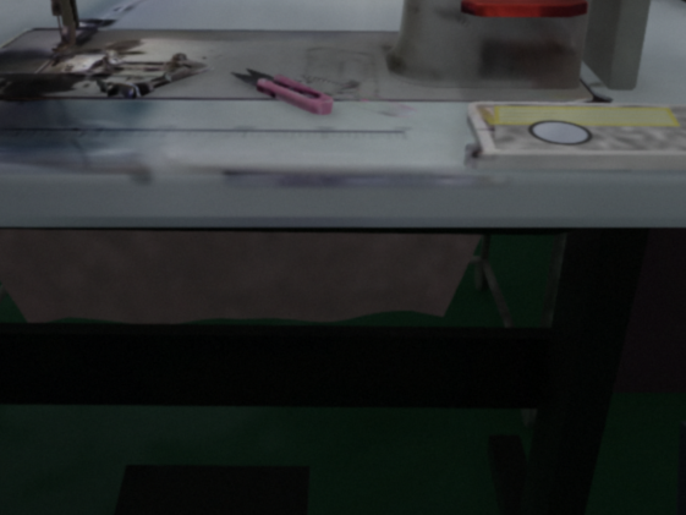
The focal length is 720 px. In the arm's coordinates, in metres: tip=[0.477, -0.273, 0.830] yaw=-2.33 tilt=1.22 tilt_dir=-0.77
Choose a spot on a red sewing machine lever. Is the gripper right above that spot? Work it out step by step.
Red sewing machine lever: at (520, 9)
Spot straight below the gripper: below the image
Offset right in the image: about 0.116 m
Offset up in the image: about 0.427 m
Image right, in the arm's axes = (cos(yaw), sin(yaw)) = (cos(-2.33), sin(-2.33)) = (-0.688, -0.725)
Image up, in the arm's axes = (-sin(yaw), cos(yaw)) = (0.725, -0.688)
Move = offset right * image right + offset up * image up = 0.116 * (-0.688, -0.725) + 0.427 * (0.725, -0.688) = (0.230, -0.378) m
Target = tip + move = (0.477, -0.273) + (0.230, -0.378) = (0.707, -0.651) m
Distance to move = sqrt(0.230^2 + (-0.378)^2) = 0.442 m
Lined up (within 0.02 m)? 0.442 >= 0.02, so no
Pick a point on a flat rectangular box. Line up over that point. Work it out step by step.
Flat rectangular box: at (619, 138)
Spot straight below the gripper: below the image
Offset right in the image: about 0.166 m
Offset up in the image: about 0.344 m
Image right, in the arm's axes = (cos(yaw), sin(yaw)) = (cos(-2.33), sin(-2.33)) = (-0.688, -0.725)
Image up, in the arm's axes = (-sin(yaw), cos(yaw)) = (0.725, -0.688)
Move = offset right * image right + offset up * image up = 0.166 * (-0.688, -0.725) + 0.344 * (0.725, -0.688) = (0.135, -0.357) m
Target = tip + move = (0.477, -0.273) + (0.135, -0.357) = (0.612, -0.630) m
Distance to move = sqrt(0.135^2 + (-0.357)^2) = 0.382 m
Already lined up (within 0.02 m)? 0.382 >= 0.02, so no
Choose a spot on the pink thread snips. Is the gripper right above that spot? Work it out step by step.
Pink thread snips: at (284, 91)
Spot straight below the gripper: below the image
Offset right in the image: about -0.044 m
Offset up in the image: about 0.424 m
Image right, in the arm's axes = (cos(yaw), sin(yaw)) = (cos(-2.33), sin(-2.33)) = (-0.688, -0.725)
Image up, in the arm's axes = (-sin(yaw), cos(yaw)) = (0.725, -0.688)
Move = offset right * image right + offset up * image up = -0.044 * (-0.688, -0.725) + 0.424 * (0.725, -0.688) = (0.338, -0.260) m
Target = tip + move = (0.477, -0.273) + (0.338, -0.260) = (0.815, -0.533) m
Distance to move = sqrt(0.338^2 + (-0.260)^2) = 0.426 m
Lined up (within 0.02 m)? 0.426 >= 0.02, so no
